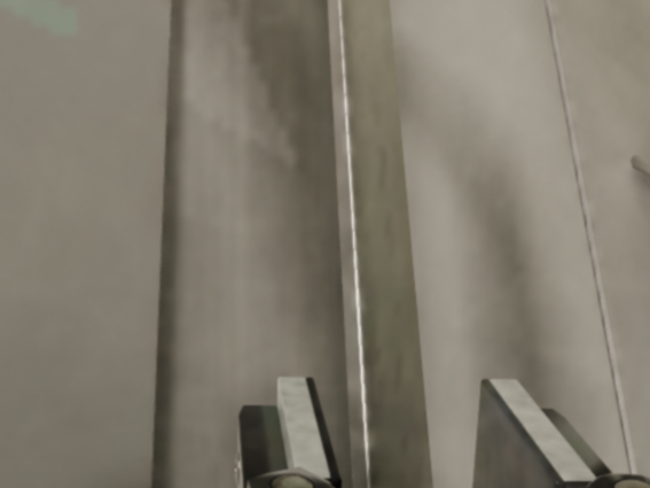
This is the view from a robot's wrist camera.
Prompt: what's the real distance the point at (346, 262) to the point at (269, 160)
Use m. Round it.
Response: 0.04 m

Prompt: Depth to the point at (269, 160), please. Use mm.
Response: 222 mm

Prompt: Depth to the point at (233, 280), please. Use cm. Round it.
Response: 20 cm

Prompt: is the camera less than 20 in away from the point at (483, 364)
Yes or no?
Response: yes

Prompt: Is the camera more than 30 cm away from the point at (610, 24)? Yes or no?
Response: yes

